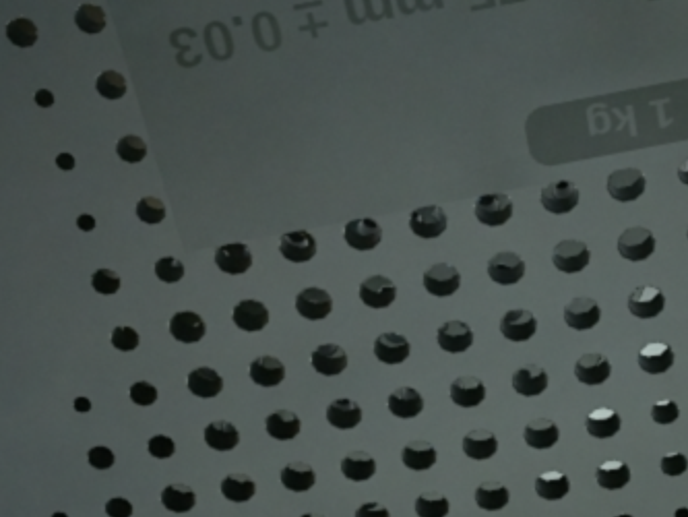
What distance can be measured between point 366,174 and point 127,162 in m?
0.02

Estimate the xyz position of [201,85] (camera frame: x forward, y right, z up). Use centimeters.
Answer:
(9.6, -0.9, 1.1)

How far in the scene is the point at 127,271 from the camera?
10.2cm

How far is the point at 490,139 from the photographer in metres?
0.10

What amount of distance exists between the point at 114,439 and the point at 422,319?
0.03 meters

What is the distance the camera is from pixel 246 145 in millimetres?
97

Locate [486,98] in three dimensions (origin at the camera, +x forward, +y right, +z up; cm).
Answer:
(9.5, 0.9, 1.1)

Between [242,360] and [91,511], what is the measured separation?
0.02m

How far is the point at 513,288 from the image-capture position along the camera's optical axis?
10.1 centimetres

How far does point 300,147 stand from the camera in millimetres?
97

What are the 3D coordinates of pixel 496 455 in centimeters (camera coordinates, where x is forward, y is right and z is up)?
(10.7, 1.1, -1.5)

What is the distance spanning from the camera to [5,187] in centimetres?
10.0

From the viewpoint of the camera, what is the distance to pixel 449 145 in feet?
0.32

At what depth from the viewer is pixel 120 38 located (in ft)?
0.31

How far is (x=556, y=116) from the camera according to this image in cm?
9.5
